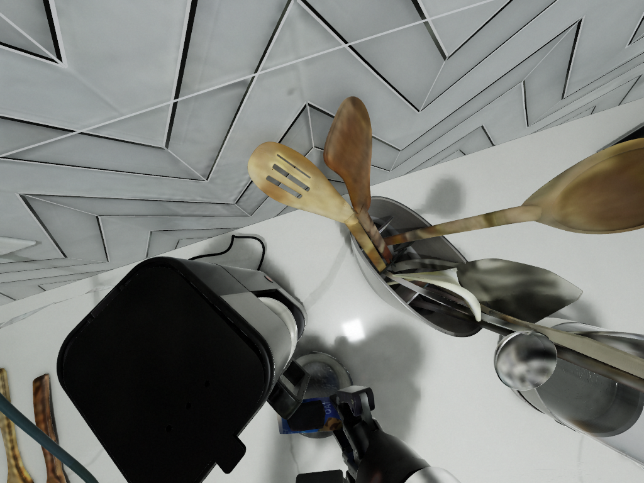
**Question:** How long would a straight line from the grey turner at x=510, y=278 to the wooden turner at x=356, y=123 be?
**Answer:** ~253 mm.

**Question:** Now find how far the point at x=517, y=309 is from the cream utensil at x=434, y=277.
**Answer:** ~109 mm.

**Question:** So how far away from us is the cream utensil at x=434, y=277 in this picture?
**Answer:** ~248 mm.

